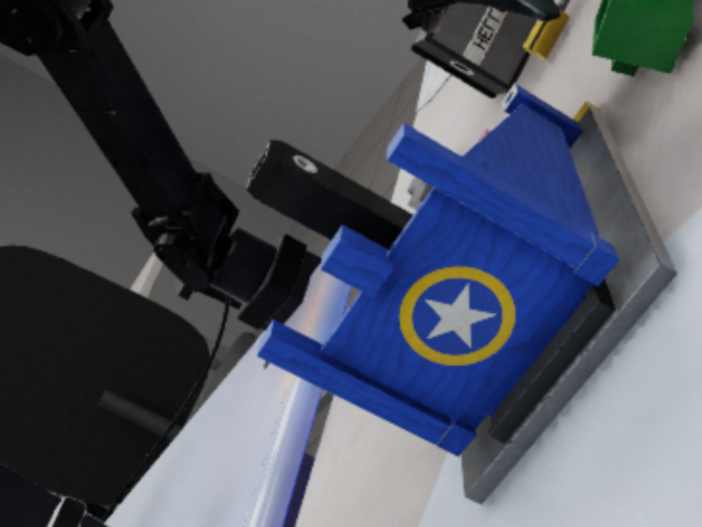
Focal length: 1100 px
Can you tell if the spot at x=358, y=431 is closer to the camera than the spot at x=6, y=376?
yes

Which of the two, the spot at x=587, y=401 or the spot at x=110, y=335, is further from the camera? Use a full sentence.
Between the spot at x=110, y=335 and the spot at x=587, y=401, the one that lies farther from the camera is the spot at x=110, y=335.

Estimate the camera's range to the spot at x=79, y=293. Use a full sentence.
The distance between the lens and the spot at x=79, y=293 is 7.6 feet.

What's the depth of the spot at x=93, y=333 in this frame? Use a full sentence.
The camera is separated from the spot at x=93, y=333 by 7.7 feet.

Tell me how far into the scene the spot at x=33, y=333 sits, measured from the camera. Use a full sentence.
The estimated depth of the spot at x=33, y=333 from the camera is 7.6 feet.

